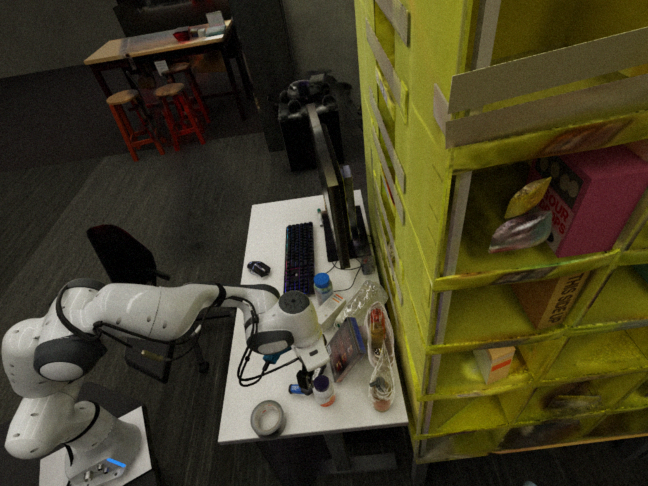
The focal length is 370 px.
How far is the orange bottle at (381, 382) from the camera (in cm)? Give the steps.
Physical size ≈ 18.1 cm
Edges: (381, 351), (381, 412)
Apparent size = 412 - 351 = 61 px
Distance from the camera = focal length × physical size / apparent size = 370 × 18.1 / 61 = 109.8 cm
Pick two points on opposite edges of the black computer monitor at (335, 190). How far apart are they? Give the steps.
Physical size ≈ 58.2 cm
Edges: (322, 123), (350, 258)
Apparent size = √((350 - 322)² + (258 - 123)²) = 138 px
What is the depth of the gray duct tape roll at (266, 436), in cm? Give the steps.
Physical size ≈ 11.3 cm
Edges: (259, 403), (276, 437)
Apparent size = √((276 - 259)² + (437 - 403)²) = 38 px
Distance from the camera = focal length × physical size / apparent size = 370 × 11.3 / 38 = 110.0 cm
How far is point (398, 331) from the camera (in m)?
1.252
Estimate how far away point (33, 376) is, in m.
0.755
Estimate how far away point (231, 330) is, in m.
2.325
